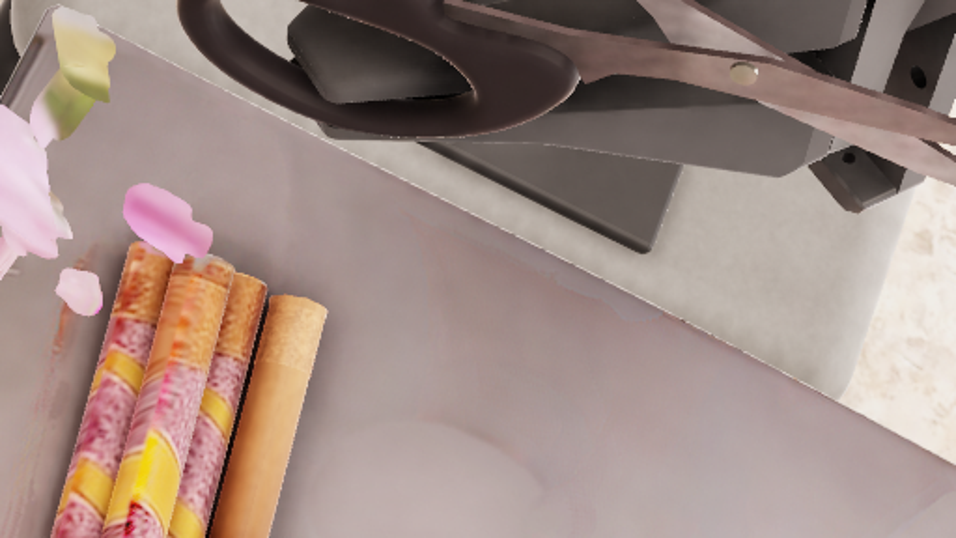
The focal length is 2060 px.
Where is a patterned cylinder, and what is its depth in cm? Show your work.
Location: (133, 495)
Opposite edges: (140, 391), (199, 407)
Span in the image = √((199 − 140)² + (407 − 391)²) = 61 px
Actual span ≈ 1.8 cm
Distance from the camera = focal length × actual span / span in the image = 2060 × 1.8 / 61 = 60.8 cm
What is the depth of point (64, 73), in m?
0.39
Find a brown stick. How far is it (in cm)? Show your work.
Location: (258, 473)
Opposite edges: (240, 413), (296, 427)
Span in the image = √((296 − 240)² + (427 − 413)²) = 58 px
Actual span ≈ 1.8 cm
Distance from the camera = focal length × actual span / span in the image = 2060 × 1.8 / 58 = 63.9 cm
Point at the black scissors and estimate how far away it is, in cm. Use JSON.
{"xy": [486, 40], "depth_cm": 27.3}
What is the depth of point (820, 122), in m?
0.27
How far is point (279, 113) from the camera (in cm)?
99.7
